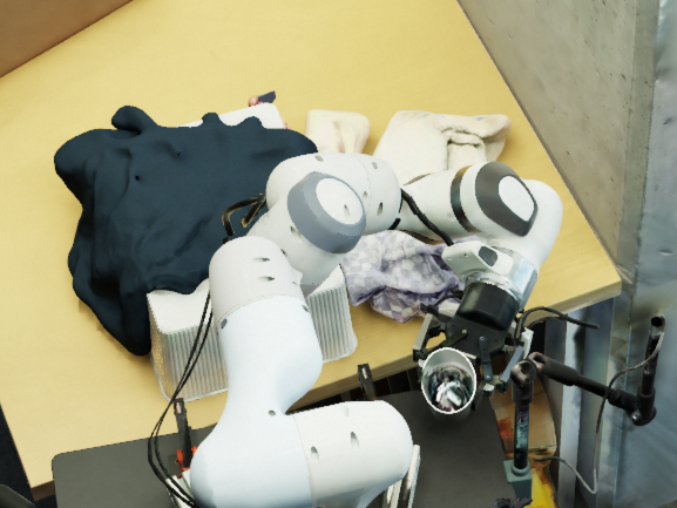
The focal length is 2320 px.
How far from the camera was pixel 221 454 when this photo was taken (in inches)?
102.54

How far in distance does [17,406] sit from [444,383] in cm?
64.5

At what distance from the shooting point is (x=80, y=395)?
333.2cm

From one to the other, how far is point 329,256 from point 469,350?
361mm

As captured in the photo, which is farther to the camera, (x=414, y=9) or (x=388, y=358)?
(x=414, y=9)

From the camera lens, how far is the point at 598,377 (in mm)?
3711

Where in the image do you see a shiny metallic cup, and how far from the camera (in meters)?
(439,391), 3.100 meters

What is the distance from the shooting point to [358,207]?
2814mm

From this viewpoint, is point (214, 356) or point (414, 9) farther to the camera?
point (414, 9)

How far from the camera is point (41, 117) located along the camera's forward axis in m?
3.66

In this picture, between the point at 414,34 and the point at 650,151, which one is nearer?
the point at 650,151

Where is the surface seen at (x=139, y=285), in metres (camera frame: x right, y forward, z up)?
(-0.279, 3.241, -0.044)

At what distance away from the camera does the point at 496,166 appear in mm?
3130

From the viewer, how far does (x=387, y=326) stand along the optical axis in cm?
338.1

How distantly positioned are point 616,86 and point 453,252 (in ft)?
1.06

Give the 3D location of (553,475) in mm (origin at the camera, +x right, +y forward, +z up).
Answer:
(356, 3852, -368)

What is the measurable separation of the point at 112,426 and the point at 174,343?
17.7 centimetres

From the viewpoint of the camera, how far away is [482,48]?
3700 millimetres
